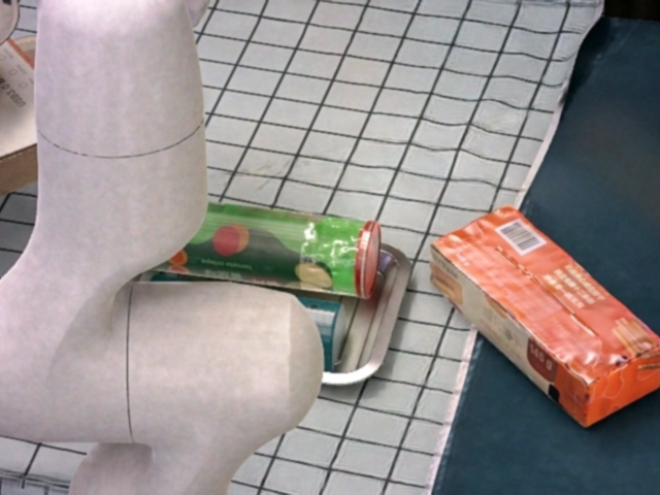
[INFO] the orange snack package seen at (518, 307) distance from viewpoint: 263 centimeters
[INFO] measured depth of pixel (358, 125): 291 centimeters
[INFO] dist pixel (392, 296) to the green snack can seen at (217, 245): 15 centimeters
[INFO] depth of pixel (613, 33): 300 centimeters
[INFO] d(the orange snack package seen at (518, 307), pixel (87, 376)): 60 centimeters
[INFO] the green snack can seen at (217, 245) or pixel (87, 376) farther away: the green snack can seen at (217, 245)
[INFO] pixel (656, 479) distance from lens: 256 centimeters
